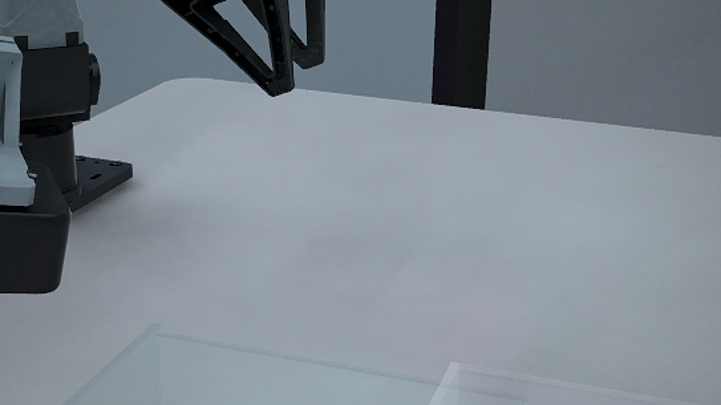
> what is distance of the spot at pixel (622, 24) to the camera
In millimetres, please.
1621
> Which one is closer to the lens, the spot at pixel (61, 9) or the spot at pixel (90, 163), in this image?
spot at pixel (61, 9)
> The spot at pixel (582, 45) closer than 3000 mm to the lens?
Yes.
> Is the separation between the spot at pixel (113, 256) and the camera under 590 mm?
No.
